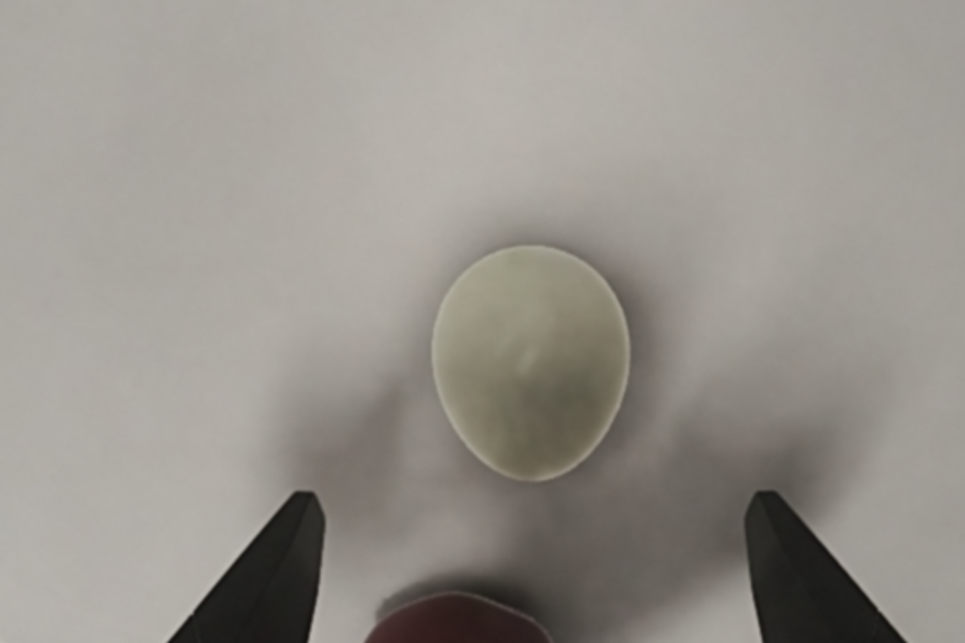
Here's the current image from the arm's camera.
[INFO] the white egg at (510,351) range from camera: 4.7 inches
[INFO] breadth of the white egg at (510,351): 1.8 inches
